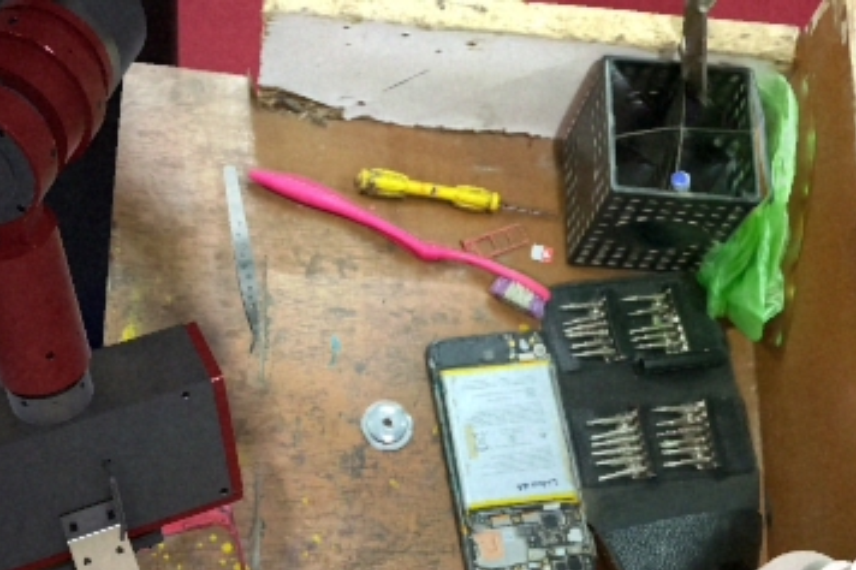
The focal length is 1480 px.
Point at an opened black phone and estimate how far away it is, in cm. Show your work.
Position in the image: (479, 438)
Edges: (447, 475), (571, 452)
Span in pixels = sqrt((571 - 447)^2 + (475 - 452)^2) = 126 px
Physical span ≈ 7.3 cm
Distance = focal length * physical span / span in pixels = 1480 * 7.3 / 126 = 85.7 cm
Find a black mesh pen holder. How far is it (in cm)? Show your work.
Position in the image: (626, 138)
Edges: (654, 271), (670, 62)
Span in pixels = sqrt((670 - 654)^2 + (271 - 62)^2) = 210 px
Physical span ≈ 12.2 cm
Distance = focal length * physical span / span in pixels = 1480 * 12.2 / 210 = 86.0 cm
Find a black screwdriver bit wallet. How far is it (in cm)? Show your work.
Position in the image: (669, 364)
Edges: (572, 454), (742, 414)
Span in pixels = sqrt((742 - 572)^2 + (454 - 414)^2) = 175 px
Physical span ≈ 10.7 cm
Distance = focal length * physical span / span in pixels = 1480 * 10.7 / 175 = 90.5 cm
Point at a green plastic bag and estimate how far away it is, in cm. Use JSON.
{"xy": [744, 294], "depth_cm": 84.9}
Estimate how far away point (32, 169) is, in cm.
55.7
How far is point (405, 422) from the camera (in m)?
0.844
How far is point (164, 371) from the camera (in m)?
0.671
